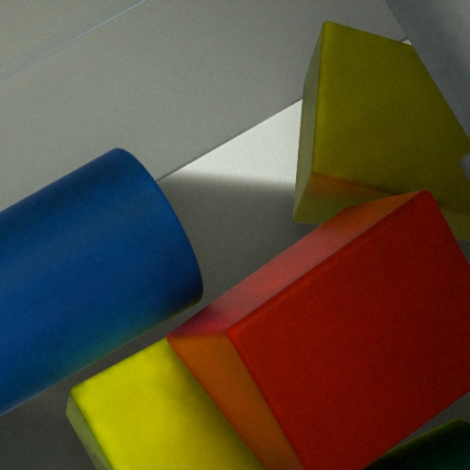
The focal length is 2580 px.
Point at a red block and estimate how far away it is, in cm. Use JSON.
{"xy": [346, 321], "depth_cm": 39.2}
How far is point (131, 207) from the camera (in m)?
0.417
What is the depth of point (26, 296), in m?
0.413
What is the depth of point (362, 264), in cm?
39.1
